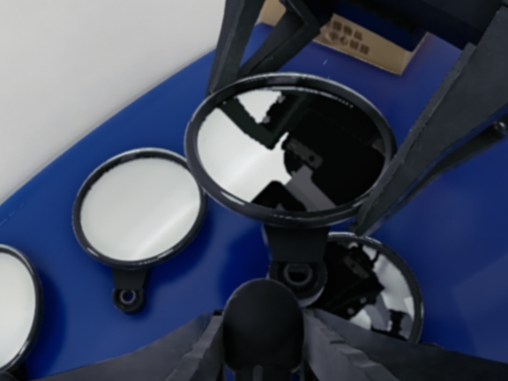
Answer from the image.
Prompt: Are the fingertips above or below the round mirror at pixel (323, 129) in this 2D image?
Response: below

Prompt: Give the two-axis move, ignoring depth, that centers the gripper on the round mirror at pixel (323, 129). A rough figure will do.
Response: 1 inch to the right / 2 inches up

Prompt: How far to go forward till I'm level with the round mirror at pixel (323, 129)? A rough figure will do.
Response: 2 inches

